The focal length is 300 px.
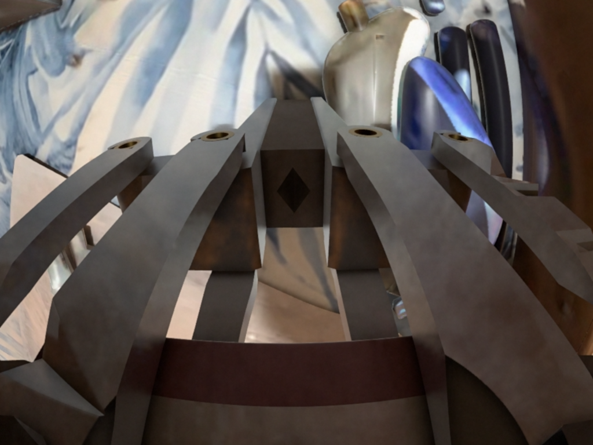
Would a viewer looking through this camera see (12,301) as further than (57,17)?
No

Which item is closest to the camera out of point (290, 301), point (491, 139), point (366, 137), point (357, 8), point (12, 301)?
point (12, 301)

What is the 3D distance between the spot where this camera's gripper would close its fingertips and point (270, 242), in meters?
0.06

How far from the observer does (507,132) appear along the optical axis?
110 millimetres

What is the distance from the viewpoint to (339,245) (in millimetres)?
56

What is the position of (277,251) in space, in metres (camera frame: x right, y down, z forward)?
(-0.010, 0.014, 0.147)

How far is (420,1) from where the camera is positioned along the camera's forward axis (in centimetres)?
10.2

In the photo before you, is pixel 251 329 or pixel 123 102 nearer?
pixel 123 102

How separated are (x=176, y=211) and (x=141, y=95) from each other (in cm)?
12.2

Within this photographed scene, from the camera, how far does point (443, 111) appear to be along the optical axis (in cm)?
9.4

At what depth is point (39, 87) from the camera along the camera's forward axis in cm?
11.0

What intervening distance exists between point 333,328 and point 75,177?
15.4cm

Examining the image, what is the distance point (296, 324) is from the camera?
0.16 meters

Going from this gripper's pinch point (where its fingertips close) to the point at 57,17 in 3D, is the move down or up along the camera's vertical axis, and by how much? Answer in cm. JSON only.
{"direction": "up", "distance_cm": 7.1}

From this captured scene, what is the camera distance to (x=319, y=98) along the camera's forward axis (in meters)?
0.11

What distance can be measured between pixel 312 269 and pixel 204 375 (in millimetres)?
134

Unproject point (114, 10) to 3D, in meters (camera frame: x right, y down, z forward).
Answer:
(-0.088, -0.102, 0.100)

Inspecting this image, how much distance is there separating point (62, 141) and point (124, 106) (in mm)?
46

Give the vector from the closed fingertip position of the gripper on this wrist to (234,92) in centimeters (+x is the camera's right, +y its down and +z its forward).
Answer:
(-2.6, -1.7, 0.5)

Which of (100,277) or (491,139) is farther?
(491,139)

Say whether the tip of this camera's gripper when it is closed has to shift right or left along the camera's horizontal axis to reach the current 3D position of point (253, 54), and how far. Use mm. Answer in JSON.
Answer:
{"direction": "left", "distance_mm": 17}

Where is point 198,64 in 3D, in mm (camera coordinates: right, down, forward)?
(-42, -69, 113)

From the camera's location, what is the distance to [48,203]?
3.1 cm

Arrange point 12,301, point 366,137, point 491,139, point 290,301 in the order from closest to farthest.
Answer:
point 12,301
point 366,137
point 491,139
point 290,301

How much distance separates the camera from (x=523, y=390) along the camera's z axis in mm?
11

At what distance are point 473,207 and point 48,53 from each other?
222 millimetres

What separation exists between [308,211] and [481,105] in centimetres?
11.5
